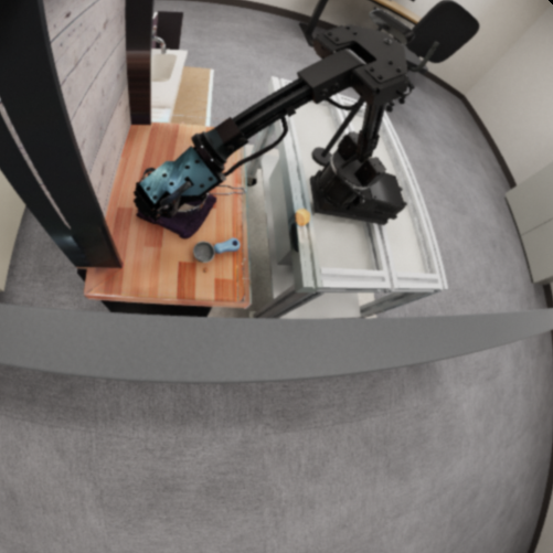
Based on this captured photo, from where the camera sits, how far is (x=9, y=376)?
64.9 cm

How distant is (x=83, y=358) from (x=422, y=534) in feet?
6.09

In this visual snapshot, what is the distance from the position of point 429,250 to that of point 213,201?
0.56 m

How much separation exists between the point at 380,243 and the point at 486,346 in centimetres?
33.8

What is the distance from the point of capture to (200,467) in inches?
31.73

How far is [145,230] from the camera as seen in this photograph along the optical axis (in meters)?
0.45

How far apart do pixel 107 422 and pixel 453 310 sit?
1780 mm

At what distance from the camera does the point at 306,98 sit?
242mm

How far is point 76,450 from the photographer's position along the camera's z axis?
0.67m

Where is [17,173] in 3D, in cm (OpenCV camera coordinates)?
(-23.5, -9.8, 16.9)

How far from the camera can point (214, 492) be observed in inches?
31.00

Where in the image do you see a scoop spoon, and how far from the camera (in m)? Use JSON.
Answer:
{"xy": [205, 252], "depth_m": 0.465}

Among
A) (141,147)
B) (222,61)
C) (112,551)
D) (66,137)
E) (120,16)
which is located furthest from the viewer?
(222,61)

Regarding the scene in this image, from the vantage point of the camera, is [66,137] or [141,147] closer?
[66,137]

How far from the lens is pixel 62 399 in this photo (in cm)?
71.3

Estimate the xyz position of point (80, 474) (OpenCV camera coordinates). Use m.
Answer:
(-0.667, 0.699, 0.643)

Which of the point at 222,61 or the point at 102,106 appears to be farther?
the point at 222,61

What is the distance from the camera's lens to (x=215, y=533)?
2.383 ft
